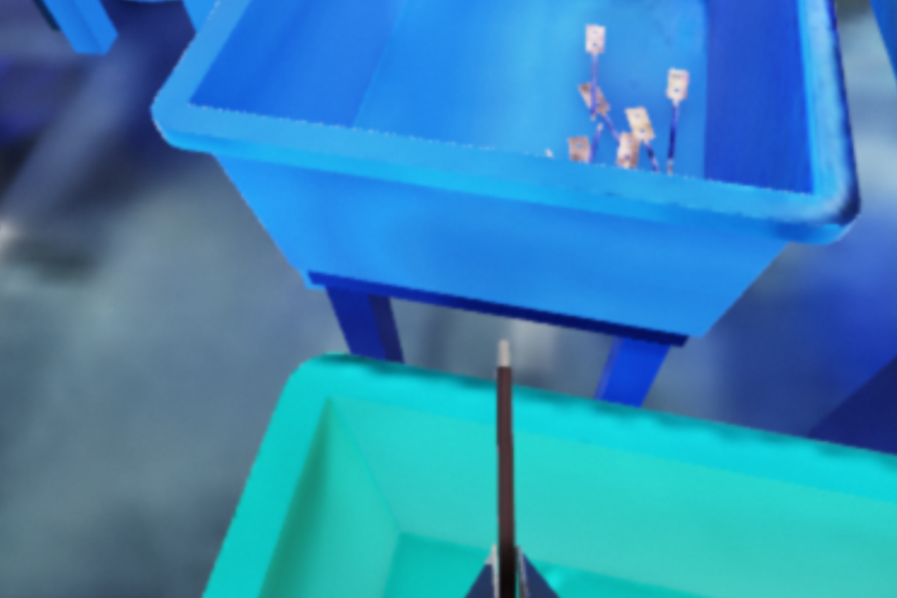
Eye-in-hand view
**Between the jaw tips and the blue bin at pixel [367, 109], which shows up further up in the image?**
In the image, the blue bin at pixel [367, 109] appears further up.

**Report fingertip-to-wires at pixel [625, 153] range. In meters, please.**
It measures 0.362 meters.

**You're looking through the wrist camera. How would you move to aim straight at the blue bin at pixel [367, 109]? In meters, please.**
The offset is 0.090 meters to the left and 0.123 meters up.

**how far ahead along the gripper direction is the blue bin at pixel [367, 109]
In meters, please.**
0.376 meters ahead.

